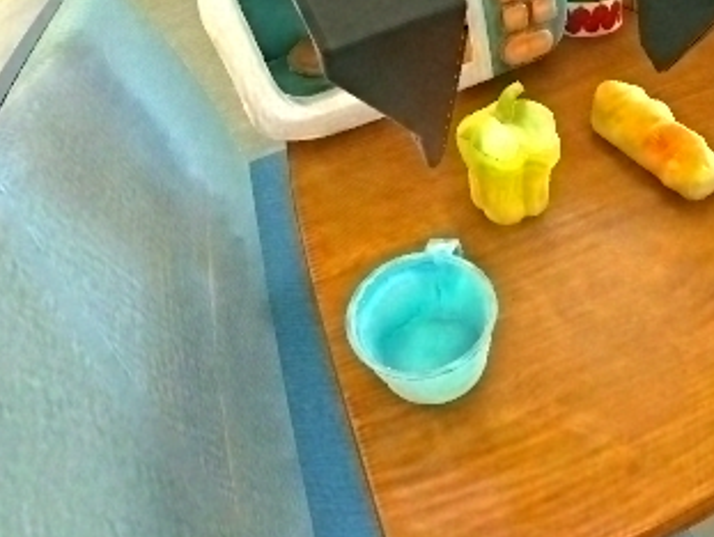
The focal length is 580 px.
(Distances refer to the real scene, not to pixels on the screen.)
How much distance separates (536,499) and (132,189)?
0.301m

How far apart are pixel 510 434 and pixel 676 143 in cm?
17.6

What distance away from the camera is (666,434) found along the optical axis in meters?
0.205

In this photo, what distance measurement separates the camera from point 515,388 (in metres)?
0.239

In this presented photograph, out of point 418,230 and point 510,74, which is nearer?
point 418,230

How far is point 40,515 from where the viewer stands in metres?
0.173

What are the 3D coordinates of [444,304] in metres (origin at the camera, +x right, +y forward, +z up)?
(0.040, 0.262, -0.016)

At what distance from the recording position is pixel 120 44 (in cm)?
43.9

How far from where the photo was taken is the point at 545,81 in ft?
1.215

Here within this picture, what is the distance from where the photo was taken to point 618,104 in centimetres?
29.8

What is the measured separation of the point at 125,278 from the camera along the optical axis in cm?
30.5

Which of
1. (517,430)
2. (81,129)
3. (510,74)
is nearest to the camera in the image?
(517,430)

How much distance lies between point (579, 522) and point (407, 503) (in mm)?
69

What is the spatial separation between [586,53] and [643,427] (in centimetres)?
28.5

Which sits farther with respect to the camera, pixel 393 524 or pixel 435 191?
pixel 435 191

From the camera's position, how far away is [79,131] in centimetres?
32.2

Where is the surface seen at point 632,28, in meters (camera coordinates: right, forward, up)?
(0.217, 0.389, 0.185)
